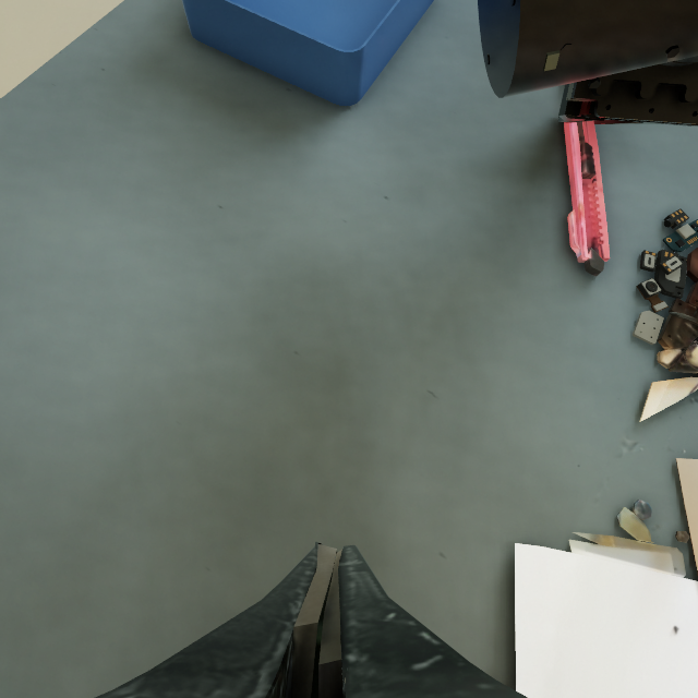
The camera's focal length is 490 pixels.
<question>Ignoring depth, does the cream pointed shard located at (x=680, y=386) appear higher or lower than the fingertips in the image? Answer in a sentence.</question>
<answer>The cream pointed shard located at (x=680, y=386) is higher in the image.</answer>
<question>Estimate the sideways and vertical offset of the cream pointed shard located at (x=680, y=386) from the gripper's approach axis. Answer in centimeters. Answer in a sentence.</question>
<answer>To line the gripper up with the cream pointed shard located at (x=680, y=386) in its own frame, it should move 17.5 cm right and 5.8 cm down.</answer>
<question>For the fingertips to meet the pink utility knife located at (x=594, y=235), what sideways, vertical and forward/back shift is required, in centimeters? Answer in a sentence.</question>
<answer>Move 14.6 cm right, 0.1 cm up and 21.0 cm forward.</answer>
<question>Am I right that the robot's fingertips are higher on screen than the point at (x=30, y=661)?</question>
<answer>Yes.</answer>
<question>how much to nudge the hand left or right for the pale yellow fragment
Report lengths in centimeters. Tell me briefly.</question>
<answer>Roughly 13.5 cm right for the pale yellow fragment.</answer>
